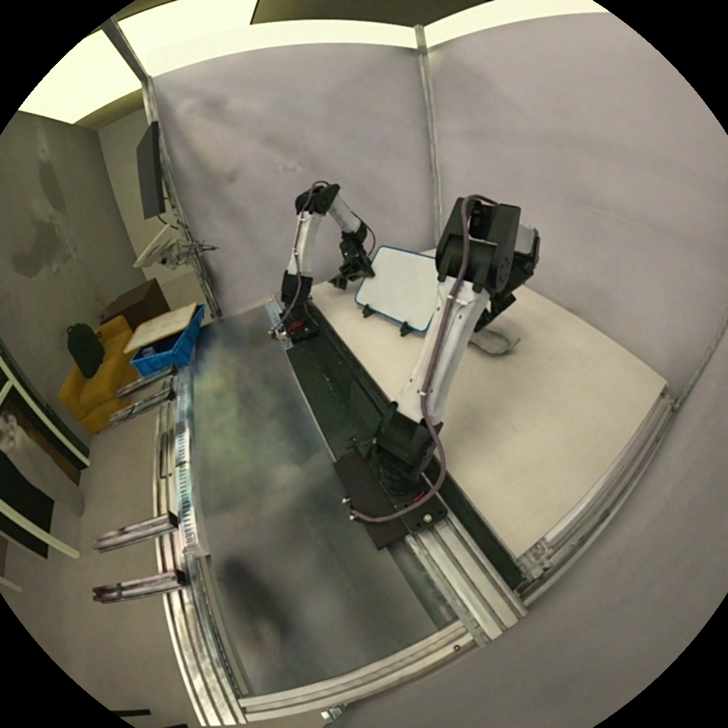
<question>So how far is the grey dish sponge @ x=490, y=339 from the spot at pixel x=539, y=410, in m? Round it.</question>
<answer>About 0.24 m</answer>
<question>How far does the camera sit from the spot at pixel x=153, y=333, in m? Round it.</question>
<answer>About 0.90 m</answer>
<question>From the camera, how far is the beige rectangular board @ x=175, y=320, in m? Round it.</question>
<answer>About 0.93 m</answer>
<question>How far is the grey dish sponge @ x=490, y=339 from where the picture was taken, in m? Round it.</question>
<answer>About 0.72 m</answer>
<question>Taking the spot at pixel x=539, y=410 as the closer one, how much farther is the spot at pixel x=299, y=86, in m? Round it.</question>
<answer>About 0.15 m</answer>
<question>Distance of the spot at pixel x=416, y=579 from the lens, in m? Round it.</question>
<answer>About 0.39 m</answer>
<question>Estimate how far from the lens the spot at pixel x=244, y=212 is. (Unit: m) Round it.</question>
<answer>About 0.92 m</answer>
